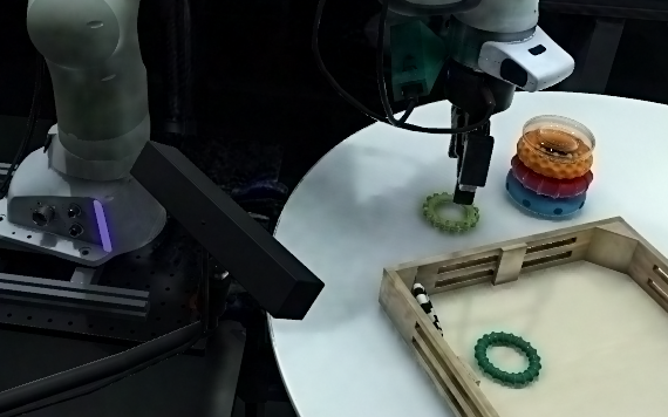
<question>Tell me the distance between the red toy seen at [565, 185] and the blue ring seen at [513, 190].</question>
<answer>6.3 centimeters</answer>
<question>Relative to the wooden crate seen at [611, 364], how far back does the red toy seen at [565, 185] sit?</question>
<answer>15.1 centimeters</answer>
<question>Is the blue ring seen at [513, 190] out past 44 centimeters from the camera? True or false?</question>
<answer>True</answer>
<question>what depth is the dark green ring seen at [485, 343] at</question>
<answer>90.1 centimeters</answer>
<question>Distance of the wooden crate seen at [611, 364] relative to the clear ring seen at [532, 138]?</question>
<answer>27.8 centimeters</answer>
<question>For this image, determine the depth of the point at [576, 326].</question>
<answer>95.2 centimeters</answer>
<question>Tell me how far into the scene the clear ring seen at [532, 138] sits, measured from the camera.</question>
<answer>105.3 centimeters</answer>
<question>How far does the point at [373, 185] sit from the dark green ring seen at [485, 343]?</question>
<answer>28.3 centimeters</answer>
